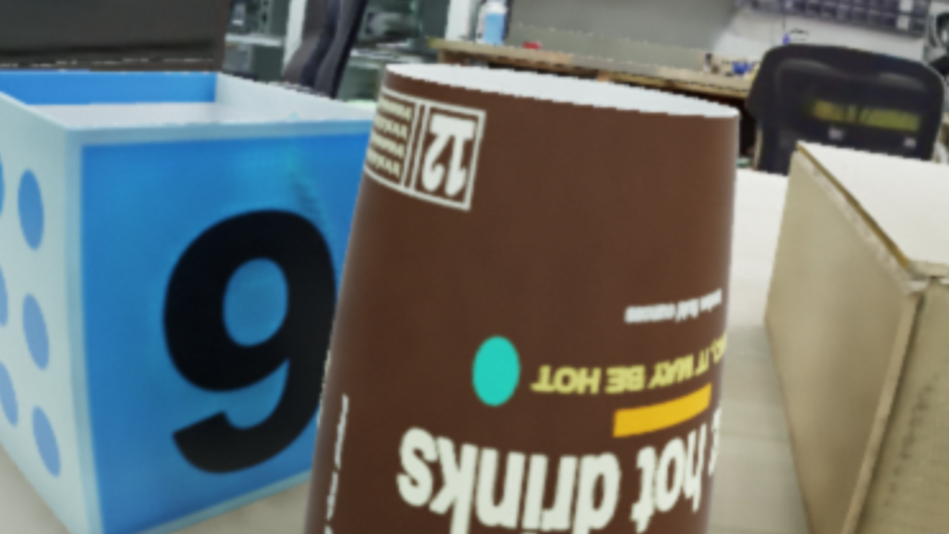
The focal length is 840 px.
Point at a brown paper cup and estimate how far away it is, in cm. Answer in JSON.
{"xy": [558, 256], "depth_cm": 11.5}
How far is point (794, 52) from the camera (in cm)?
188.3
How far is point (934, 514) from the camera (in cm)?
16.2
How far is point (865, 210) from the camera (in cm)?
21.1
